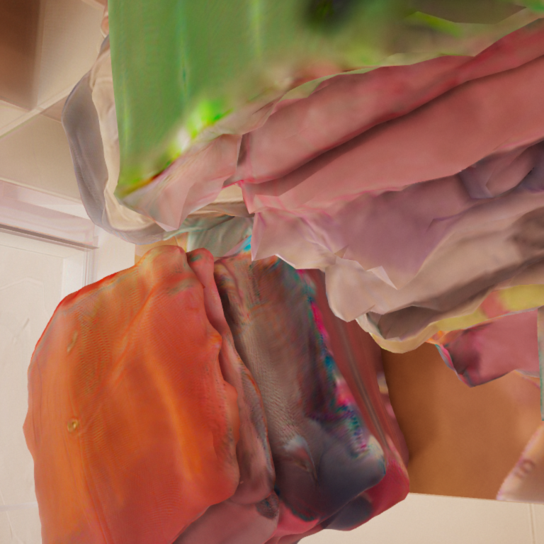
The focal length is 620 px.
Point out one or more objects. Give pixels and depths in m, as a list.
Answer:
- orange shirt [109,341]: 0.395 m

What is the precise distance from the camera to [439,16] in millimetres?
85

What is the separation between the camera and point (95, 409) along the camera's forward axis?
0.371m

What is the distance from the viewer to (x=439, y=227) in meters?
0.144

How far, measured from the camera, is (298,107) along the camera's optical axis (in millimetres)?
123

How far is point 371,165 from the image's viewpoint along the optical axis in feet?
0.422

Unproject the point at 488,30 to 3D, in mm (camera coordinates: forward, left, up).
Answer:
(85, -30, 33)

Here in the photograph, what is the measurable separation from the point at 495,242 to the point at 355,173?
1.64 inches

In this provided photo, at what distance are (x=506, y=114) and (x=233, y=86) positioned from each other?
0.164 feet

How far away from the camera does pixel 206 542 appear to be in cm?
35.1

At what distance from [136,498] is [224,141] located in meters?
0.271

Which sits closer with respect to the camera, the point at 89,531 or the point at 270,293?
the point at 89,531

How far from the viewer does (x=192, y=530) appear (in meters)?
0.344

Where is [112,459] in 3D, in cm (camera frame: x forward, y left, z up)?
(35.1, 9.0, -10.6)

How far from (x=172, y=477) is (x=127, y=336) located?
0.088 metres

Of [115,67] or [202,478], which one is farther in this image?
[202,478]

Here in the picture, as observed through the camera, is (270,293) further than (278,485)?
Yes

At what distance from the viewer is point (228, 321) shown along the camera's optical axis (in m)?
0.404
